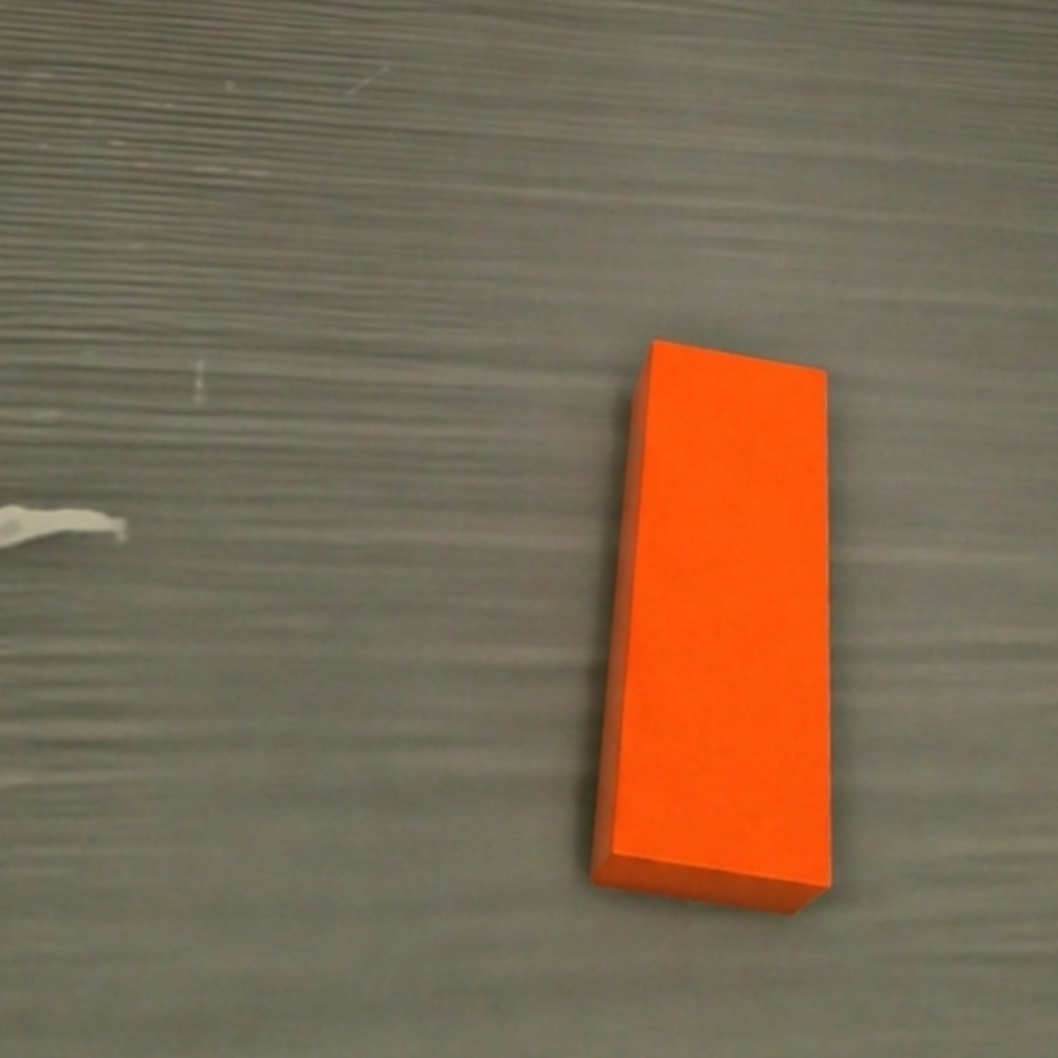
Q1. What's the grasp width for the orange red block at (690, 624)?
[A] 1.1 inches
[B] 0.6 inches
A1. A

Q2. Give me the depth of the orange red block at (690, 624).
[A] 6.2 inches
[B] 3.8 inches
A2. A

